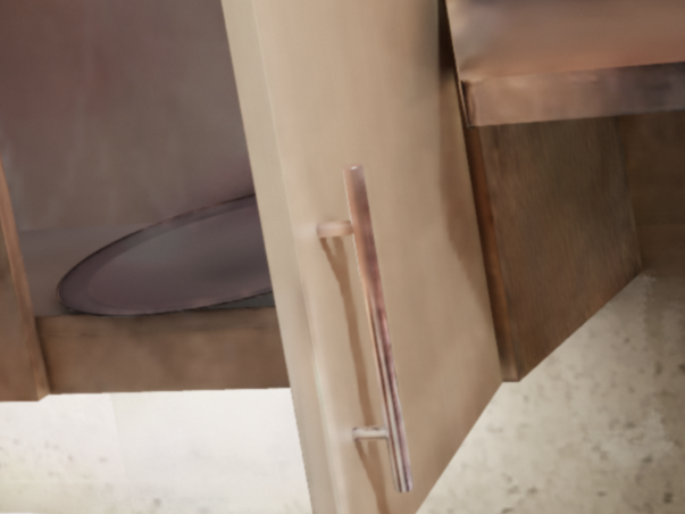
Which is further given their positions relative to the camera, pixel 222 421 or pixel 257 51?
pixel 222 421

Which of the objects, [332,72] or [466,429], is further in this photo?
[466,429]

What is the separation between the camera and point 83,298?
2097 mm

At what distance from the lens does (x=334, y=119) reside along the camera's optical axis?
1591mm

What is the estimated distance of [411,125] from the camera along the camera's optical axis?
5.752 feet

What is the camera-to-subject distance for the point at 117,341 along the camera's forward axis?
6.776 feet

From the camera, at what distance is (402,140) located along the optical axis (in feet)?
5.67

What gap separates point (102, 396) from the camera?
95.94 inches

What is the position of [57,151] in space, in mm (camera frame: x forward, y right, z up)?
(2377, -259, 96)

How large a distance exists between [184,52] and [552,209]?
0.44 m

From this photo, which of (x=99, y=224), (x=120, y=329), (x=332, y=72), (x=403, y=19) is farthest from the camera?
(x=99, y=224)

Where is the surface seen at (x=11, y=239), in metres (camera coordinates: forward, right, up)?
(2.070, -0.262, 0.014)

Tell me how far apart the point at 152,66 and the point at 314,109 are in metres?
0.77

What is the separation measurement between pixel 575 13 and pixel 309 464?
37.4cm

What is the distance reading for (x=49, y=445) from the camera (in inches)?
97.68

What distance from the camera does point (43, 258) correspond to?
2290mm

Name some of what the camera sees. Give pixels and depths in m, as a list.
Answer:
- plate (160, 268): 2.128 m
- open cabinet door (358, 398): 1.588 m

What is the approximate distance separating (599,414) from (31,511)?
60.7 cm
